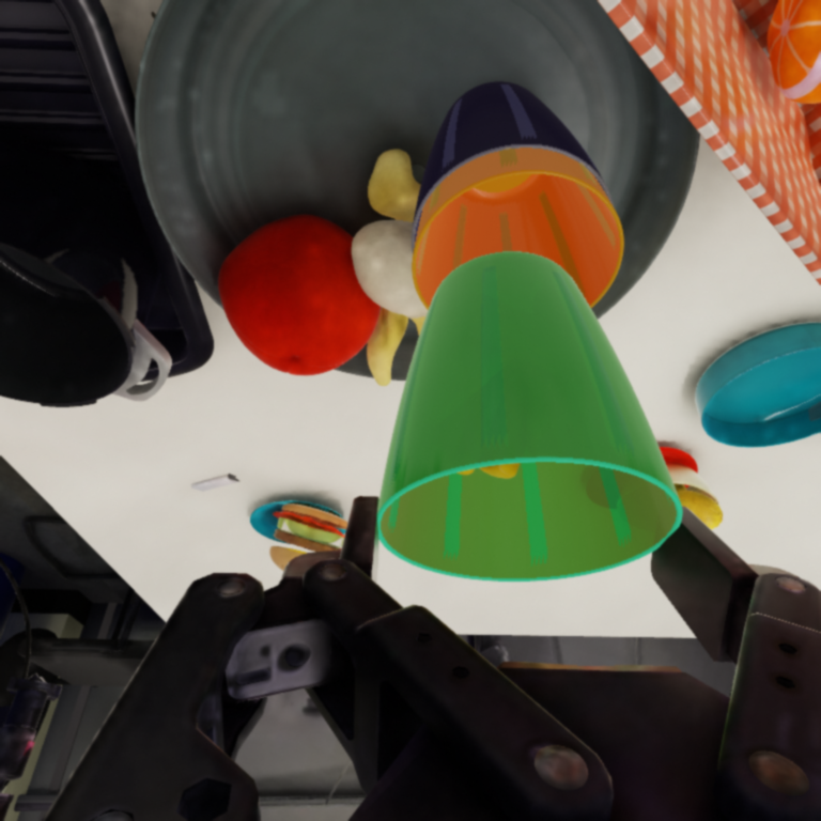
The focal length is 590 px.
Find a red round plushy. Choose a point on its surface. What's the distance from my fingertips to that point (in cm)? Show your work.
Where the fingertips would meet: pixel (510, 516), depth ~ 17.0 cm
Red round plushy: pixel (301, 324), depth ~ 28.0 cm
Ahead = object depth - fingertip depth = 28.0 - 17.0 = 11.0 cm
Right of the fingertips ~ -8.1 cm
Down from the fingertips ~ -7.2 cm
Distance = sqrt(ahead**2 + right**2 + down**2) = sqrt(11.0**2 + (-8.1)**2 + (-7.2)**2) = 15.4 cm
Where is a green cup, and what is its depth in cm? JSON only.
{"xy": [515, 313], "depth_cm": 15.4}
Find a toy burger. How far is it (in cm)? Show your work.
Position in the image: (295, 526)
Edges: (302, 547), (313, 507)
Size in pixels = sqrt((313 - 302)**2 + (547 - 507)**2) = 41 px
True size ~ 3.7 cm
Distance from the camera = focal length * true size / size in pixels = 590 * 3.7 / 41 = 53.2 cm
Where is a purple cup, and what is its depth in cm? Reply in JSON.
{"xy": [458, 138], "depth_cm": 21.9}
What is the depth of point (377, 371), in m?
0.332
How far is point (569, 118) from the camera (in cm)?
27.3
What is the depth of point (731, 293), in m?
0.364
